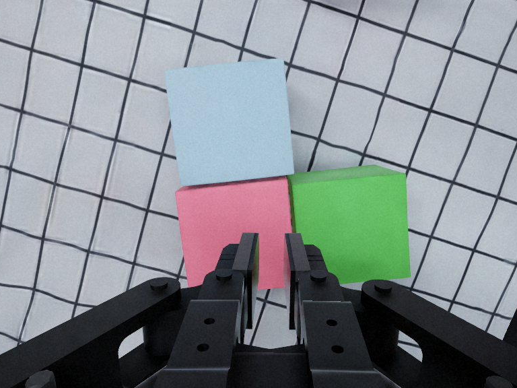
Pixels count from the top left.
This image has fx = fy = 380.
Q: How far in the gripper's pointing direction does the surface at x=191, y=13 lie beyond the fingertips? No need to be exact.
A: 17 cm
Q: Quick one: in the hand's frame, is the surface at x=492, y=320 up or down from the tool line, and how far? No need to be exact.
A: Down by 12 cm
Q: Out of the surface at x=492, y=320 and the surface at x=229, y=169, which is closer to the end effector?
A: The surface at x=229, y=169
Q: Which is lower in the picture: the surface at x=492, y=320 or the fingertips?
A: The surface at x=492, y=320
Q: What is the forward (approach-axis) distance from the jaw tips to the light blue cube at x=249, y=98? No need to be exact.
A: 9 cm
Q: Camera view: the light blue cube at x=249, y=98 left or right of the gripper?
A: Left
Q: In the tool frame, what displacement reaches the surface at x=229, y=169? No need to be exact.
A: Left by 3 cm; up by 2 cm; forward by 9 cm
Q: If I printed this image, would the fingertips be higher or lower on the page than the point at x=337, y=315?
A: Higher
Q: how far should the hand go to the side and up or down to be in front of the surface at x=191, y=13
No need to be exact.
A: Left by 6 cm; up by 12 cm
